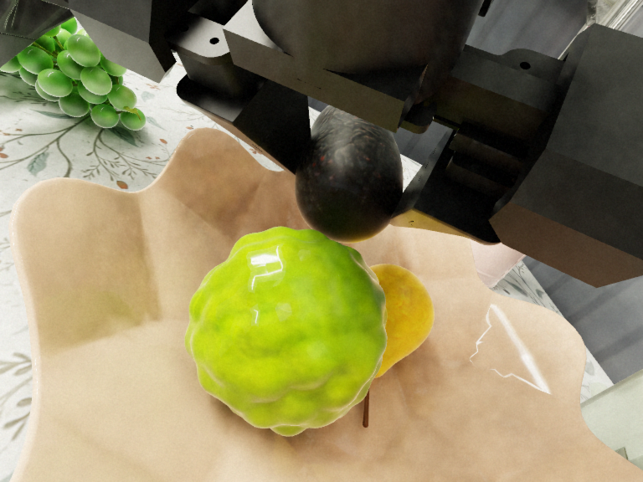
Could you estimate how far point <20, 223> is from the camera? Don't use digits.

Eight centimetres

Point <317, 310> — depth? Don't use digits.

Ten centimetres

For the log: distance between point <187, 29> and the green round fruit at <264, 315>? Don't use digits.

Ten centimetres

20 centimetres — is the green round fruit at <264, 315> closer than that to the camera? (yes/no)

Yes

